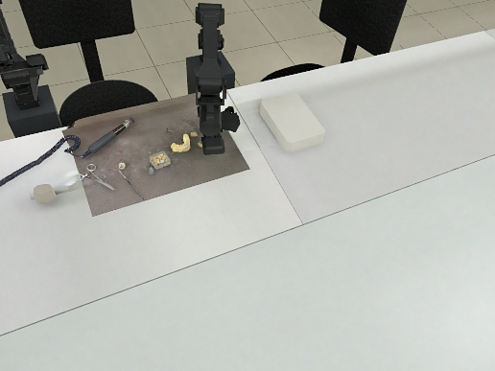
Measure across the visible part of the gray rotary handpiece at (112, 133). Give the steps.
Actual span ≈ 20.1 cm
Edge pixels: (83, 156), (133, 118)
Apparent span = √((133 - 83)² + (156 - 118)²) = 63 px
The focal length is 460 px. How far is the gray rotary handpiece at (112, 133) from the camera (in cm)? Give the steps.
Distance from the camera = focal length · actual span / apparent span = 460 · 20.1 / 63 = 146.8 cm
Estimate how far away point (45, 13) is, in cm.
173.6
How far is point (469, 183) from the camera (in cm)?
146.9
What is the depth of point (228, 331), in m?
1.08
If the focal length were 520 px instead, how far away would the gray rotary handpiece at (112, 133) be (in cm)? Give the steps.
Distance from the camera = focal length · actual span / apparent span = 520 · 20.1 / 63 = 165.9 cm
